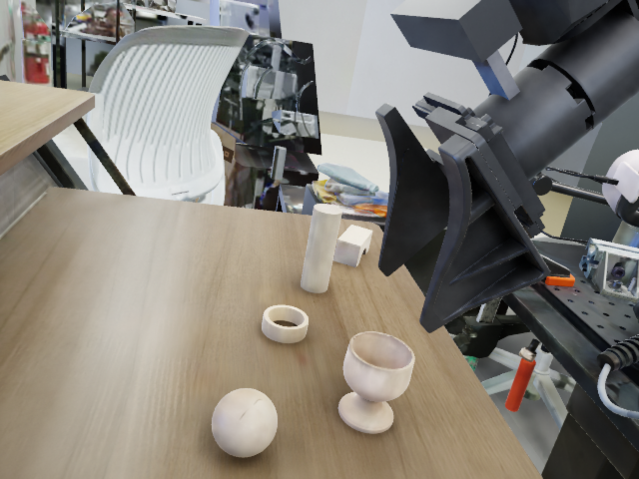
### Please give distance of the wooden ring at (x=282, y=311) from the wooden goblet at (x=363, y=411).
13.9 cm.

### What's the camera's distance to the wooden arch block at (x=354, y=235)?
64.5 cm.

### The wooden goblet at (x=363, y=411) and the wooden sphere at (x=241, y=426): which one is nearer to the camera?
The wooden sphere.

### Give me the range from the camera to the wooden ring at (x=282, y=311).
48.6 cm.

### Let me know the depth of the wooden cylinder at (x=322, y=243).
52.8 cm.

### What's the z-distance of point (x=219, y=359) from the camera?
42.2 cm.

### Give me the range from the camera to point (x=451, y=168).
27.3 cm.

